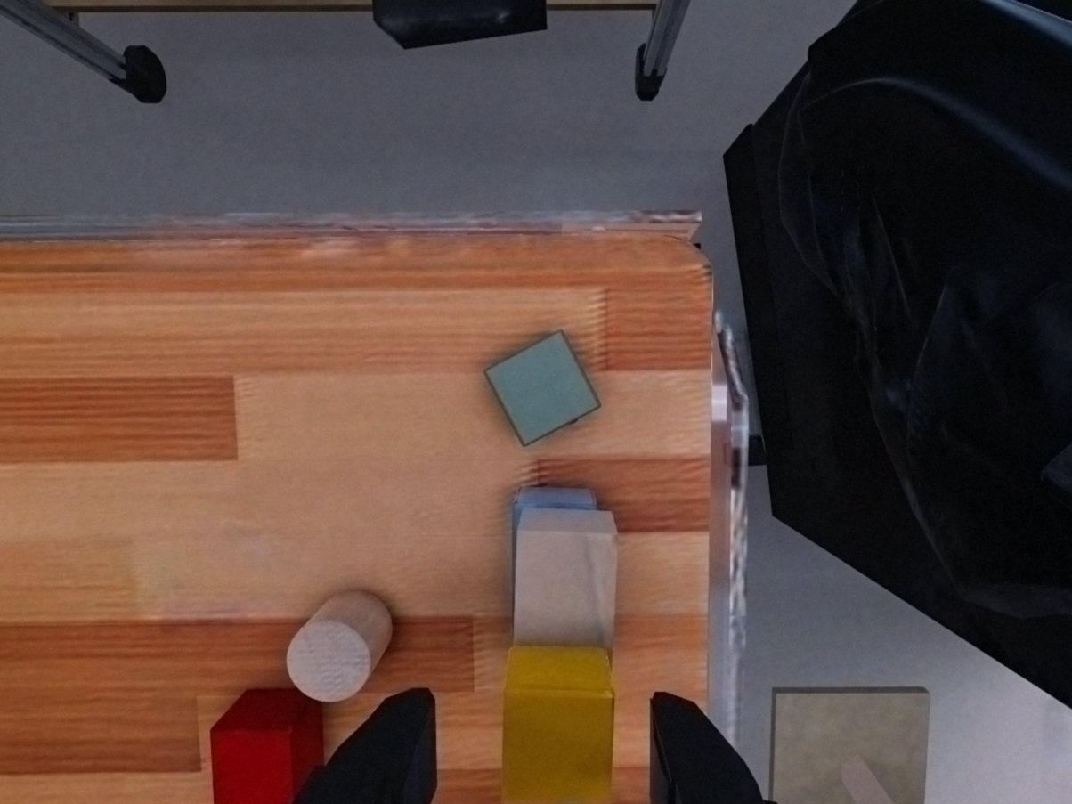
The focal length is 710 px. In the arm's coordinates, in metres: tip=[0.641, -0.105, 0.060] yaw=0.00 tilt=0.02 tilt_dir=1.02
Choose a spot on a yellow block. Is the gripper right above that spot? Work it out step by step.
Yellow block: pixel (543, 730)
Spot straight below the gripper: (543, 724)
Gap right in the picture ≈ 0.000 m
Gap up in the picture ≈ -0.002 m
Picture right, in the arm's axes = (cos(yaw), sin(yaw)) = (cos(0.00), sin(0.00)) = (1.000, 0.000)
Picture up, in the arm's axes = (-sin(yaw), cos(yaw)) = (0.000, 1.000)
Move = gap right * picture right + gap up * picture up = 0.000 * (1.000, 0.000) + (-0.002) * (0.000, 1.000) = (0.000, -0.002) m
New position = tip + move = (0.641, -0.105) + (0.000, -0.002) = (0.641, -0.107) m
Length of the move = sqrt(0.000^2 + (-0.002)^2) = 0.002 m
Lined up (within 0.02 m)? 0.002 < 0.02, so yes
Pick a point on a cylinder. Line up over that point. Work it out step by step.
Cylinder: pixel (361, 638)
Spot straight below the gripper: (543, 724)
Gap right in the picture ≈ -0.062 m
Gap up in the picture ≈ -0.001 m
Picture right, in the arm's axes = (cos(yaw), sin(yaw)) = (cos(0.00), sin(0.00)) = (1.000, 0.000)
Picture up, in the arm's axes = (-sin(yaw), cos(yaw)) = (0.000, 1.000)
Move = gap right * picture right + gap up * picture up = -0.062 * (1.000, 0.000) + (-0.001) * (0.000, 1.000) = (-0.062, -0.001) m
New position = tip + move = (0.641, -0.105) + (-0.062, -0.001) = (0.579, -0.106) m
Length of the move = sqrt((-0.062)^2 + (-0.001)^2) = 0.062 m
Lined up before the move (within 0.02 m)? 0.062 >= 0.02, so no
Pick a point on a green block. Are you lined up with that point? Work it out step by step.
Green block: pixel (556, 396)
Spot straight below the gripper: (543, 724)
Gap right in the picture ≈ 0.003 m
Gap up in the picture ≈ 0.080 m
Picture right, in the arm's axes = (cos(yaw), sin(yaw)) = (cos(0.00), sin(0.00)) = (1.000, 0.000)
Picture up, in the arm's axes = (-sin(yaw), cos(yaw)) = (0.000, 1.000)
Move = gap right * picture right + gap up * picture up = 0.003 * (1.000, 0.000) + 0.080 * (0.000, 1.000) = (0.003, 0.080) m
New position = tip + move = (0.641, -0.105) + (0.003, 0.080) = (0.644, -0.025) m
Length of the move = sqrt(0.003^2 + 0.080^2) = 0.080 m
Lined up (within 0.02 m)? 0.080 >= 0.02, so no
